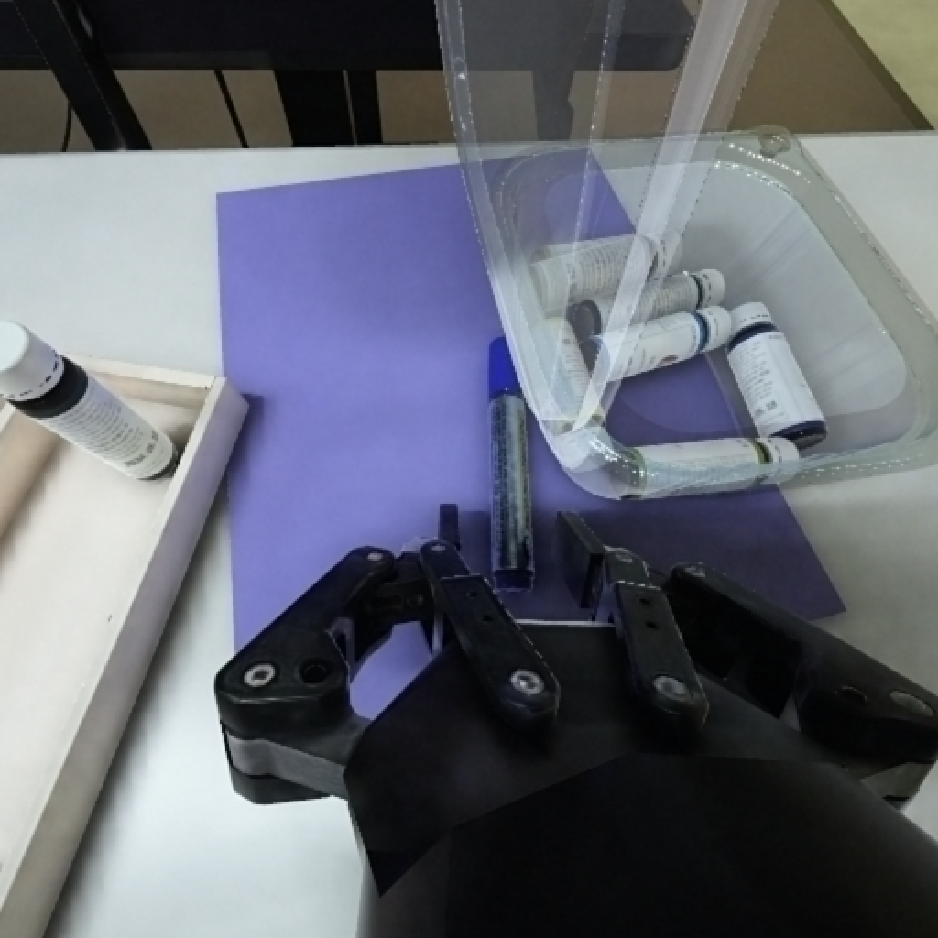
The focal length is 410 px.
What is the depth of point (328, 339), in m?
0.23
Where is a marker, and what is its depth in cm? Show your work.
Position in the image: (513, 473)
Endpoints: (503, 390), (514, 593)
Apparent span = sqrt((514 - 503)**2 + (593 - 390)**2) = 203 px
Real span ~ 9.4 cm
Depth = focal length * real span / apparent span = 410 * 9.4 / 203 = 19.0 cm
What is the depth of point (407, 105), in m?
1.51
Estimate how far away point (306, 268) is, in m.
0.25
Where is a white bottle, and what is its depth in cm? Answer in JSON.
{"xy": [753, 347], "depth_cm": 20.2}
